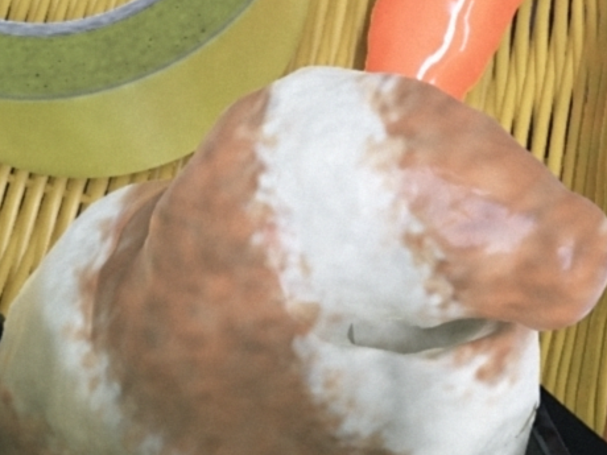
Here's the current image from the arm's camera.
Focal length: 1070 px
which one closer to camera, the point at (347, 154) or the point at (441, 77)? The point at (347, 154)
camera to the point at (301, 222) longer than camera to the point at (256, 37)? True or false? False
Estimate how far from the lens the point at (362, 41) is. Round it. 27 cm
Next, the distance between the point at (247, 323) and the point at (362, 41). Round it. 19 cm
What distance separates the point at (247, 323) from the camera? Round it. 9 cm
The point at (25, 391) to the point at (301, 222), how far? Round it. 3 cm
